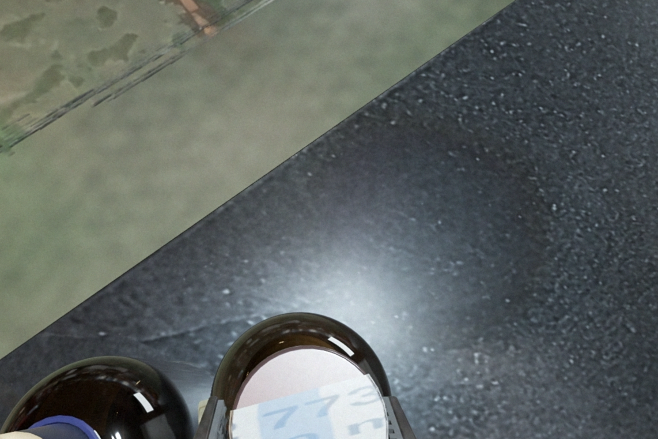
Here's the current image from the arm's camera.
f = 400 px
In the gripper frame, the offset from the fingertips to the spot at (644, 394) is 29.4 cm to the right, 11.1 cm down and 15.8 cm forward.
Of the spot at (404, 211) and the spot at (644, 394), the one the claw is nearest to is the spot at (404, 211).
